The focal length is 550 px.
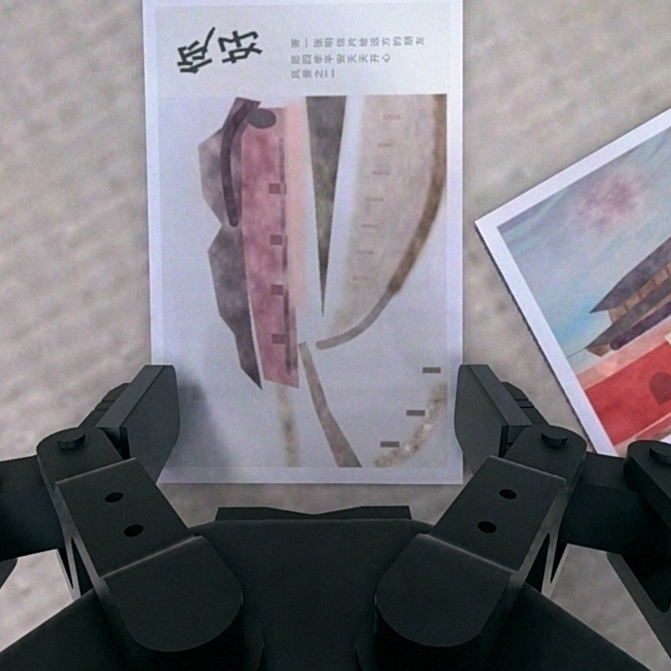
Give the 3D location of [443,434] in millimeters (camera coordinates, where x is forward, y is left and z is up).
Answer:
(163, -32, -29)

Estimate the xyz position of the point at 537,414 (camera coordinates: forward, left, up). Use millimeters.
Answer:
(127, -47, -18)

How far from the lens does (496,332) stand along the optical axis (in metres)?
0.165

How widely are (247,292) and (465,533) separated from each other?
103 millimetres

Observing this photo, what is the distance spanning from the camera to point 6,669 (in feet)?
0.198

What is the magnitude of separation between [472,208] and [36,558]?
16.8cm

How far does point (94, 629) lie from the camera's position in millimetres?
66

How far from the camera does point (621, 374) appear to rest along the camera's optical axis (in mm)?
163

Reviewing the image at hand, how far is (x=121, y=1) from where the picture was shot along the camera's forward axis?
156 mm

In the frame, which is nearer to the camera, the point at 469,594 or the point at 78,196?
the point at 469,594

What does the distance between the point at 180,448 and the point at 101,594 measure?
97 mm

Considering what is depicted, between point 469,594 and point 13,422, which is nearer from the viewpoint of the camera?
point 469,594

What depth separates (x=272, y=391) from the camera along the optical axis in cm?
16.1

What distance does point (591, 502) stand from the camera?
4.03 inches

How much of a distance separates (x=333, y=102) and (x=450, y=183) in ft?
0.132

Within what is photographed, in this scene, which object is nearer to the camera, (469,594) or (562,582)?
(469,594)

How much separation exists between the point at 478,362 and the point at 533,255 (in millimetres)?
35

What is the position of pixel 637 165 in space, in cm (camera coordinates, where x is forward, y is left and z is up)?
(15.8, -8.7, 4.9)

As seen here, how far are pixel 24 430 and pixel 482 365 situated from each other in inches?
5.28

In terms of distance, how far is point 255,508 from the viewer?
0.089 m

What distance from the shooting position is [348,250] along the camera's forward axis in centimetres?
15.9
